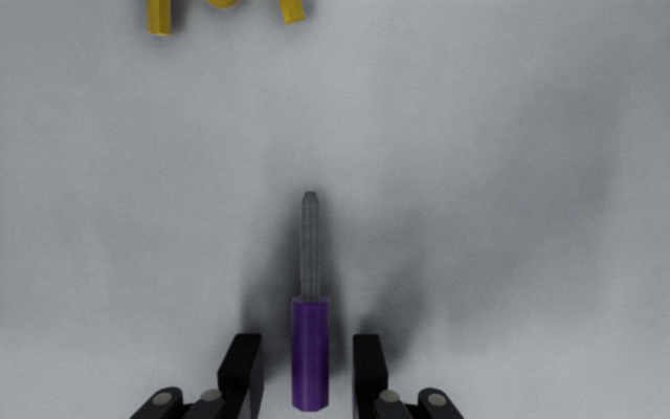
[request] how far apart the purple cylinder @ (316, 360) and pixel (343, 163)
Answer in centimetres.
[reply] About 5 centimeters
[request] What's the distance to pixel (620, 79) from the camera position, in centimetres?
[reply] About 11 centimeters
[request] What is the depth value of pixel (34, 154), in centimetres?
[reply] About 11 centimeters
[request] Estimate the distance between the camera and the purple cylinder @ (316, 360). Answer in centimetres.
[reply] About 11 centimeters
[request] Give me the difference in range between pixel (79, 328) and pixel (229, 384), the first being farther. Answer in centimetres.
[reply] About 2 centimeters
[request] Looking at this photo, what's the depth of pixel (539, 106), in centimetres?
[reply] About 11 centimeters
